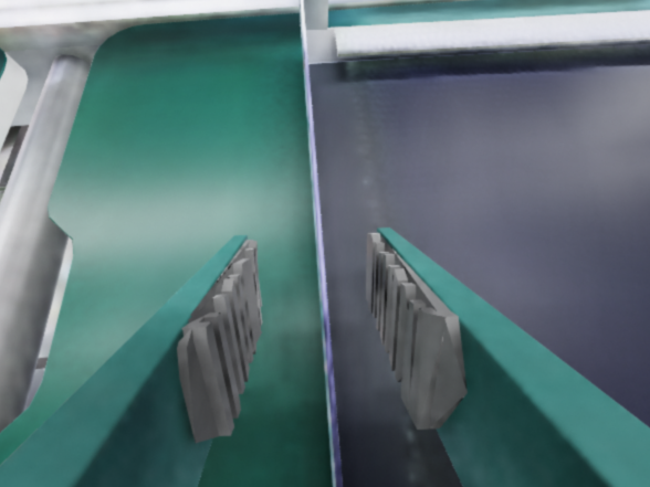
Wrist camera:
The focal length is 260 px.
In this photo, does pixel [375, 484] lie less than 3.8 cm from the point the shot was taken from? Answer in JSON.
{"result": false}

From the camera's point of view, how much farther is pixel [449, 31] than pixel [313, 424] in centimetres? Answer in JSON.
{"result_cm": 3.7}

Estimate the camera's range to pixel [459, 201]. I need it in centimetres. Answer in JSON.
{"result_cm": 13.6}

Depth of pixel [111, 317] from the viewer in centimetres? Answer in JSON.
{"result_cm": 12.9}

